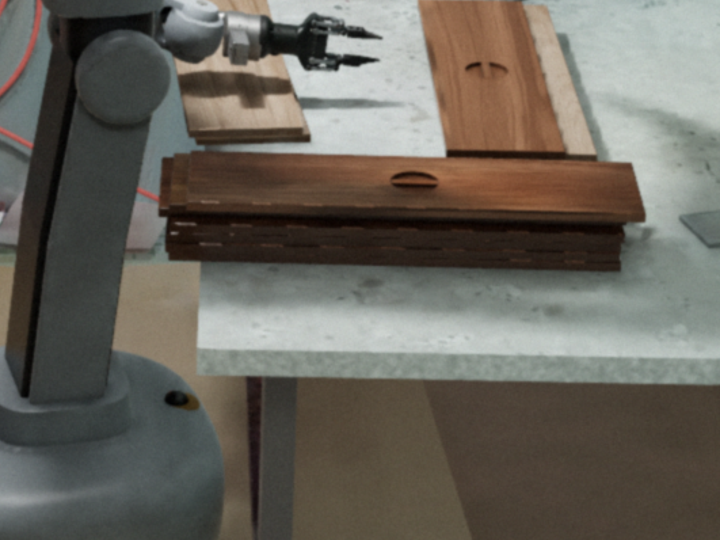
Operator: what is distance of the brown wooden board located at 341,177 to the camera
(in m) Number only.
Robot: 3.92
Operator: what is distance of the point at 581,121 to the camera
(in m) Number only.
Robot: 4.26
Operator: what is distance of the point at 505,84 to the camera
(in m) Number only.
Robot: 4.34
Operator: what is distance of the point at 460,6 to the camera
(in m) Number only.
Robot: 4.66
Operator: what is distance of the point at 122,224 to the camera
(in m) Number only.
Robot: 4.20
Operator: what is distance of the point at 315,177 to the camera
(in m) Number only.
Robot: 3.91
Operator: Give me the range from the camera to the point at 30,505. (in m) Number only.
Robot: 4.20
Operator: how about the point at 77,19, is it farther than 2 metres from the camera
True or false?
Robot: true
